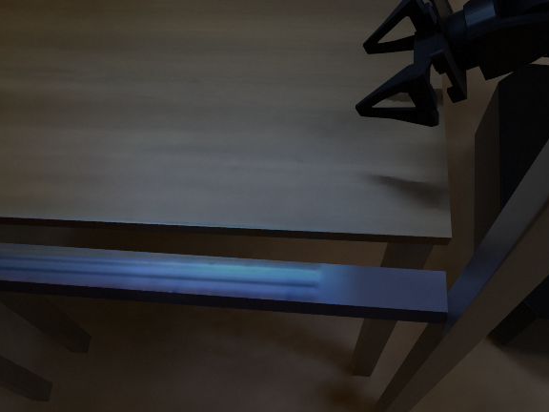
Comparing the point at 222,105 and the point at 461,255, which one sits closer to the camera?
the point at 222,105

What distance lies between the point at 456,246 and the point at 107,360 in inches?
33.88

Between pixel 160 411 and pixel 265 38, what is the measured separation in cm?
86.3

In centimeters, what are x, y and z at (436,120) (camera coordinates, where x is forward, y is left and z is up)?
(57.2, -15.7, 8.3)

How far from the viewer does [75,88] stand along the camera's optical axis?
742 millimetres

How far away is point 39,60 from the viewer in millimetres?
767

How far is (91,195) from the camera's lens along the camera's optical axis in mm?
666

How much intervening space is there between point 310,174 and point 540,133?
0.806 metres

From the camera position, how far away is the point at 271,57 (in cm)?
75.1

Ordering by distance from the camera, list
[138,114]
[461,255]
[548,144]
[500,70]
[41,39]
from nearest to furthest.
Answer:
[548,144] < [500,70] < [138,114] < [41,39] < [461,255]

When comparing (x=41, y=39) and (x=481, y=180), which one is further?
(x=481, y=180)

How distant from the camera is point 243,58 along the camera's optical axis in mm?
752

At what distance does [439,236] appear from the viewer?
0.624 m

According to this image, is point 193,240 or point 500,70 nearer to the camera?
point 500,70

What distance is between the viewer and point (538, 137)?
1.260m

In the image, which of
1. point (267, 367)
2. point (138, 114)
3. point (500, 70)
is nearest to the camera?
point (500, 70)

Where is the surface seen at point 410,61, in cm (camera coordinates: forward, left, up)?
(73.8, -17.0, 18.1)

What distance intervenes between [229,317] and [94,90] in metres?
0.749

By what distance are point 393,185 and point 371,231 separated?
0.206 ft

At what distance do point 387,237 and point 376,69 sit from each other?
0.228m

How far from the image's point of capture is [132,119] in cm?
71.4

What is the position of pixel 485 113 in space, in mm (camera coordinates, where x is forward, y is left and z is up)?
(1424, -508, 222)

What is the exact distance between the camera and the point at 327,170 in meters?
0.669
